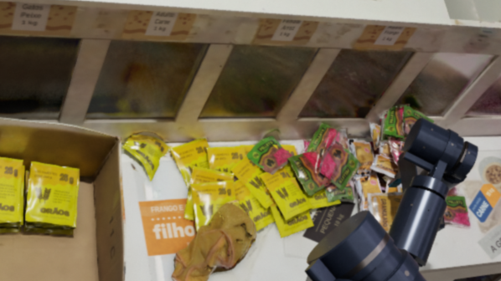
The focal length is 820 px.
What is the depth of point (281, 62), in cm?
147.6
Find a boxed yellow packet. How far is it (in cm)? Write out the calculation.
Location: (49, 186)
Opposite edges: (49, 223), (55, 164)
Apparent span = sqrt((55 - 49)^2 + (223 - 164)^2) = 59 px
Actual span: about 10.1 cm
Depth = focal length * actual span / apparent span = 820 * 10.1 / 59 = 140.4 cm
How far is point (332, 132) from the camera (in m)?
1.70
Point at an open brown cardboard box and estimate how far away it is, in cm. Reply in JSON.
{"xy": [23, 264], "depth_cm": 134.8}
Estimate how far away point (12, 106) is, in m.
1.35
